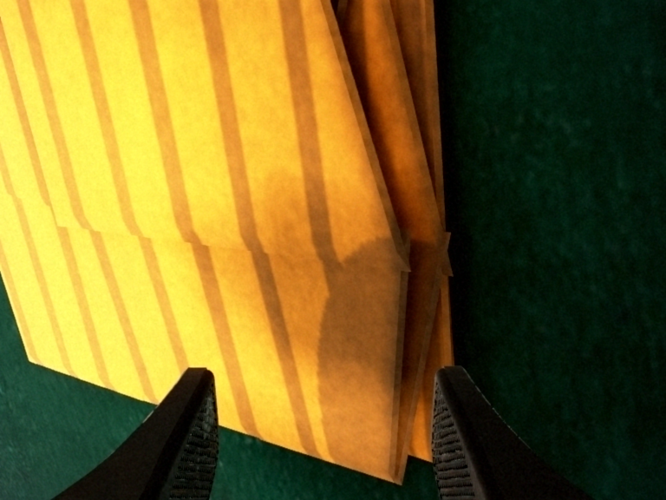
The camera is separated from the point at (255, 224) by twenty-one centimetres.
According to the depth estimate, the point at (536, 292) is twenty centimetres from the camera.
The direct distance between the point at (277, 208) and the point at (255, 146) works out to two centimetres.
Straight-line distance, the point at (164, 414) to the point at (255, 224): eight centimetres.
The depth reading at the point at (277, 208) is twenty centimetres.
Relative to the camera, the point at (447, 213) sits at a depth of twenty centimetres.
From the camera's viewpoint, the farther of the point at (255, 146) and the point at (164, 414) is the point at (255, 146).
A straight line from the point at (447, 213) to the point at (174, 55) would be nine centimetres long.
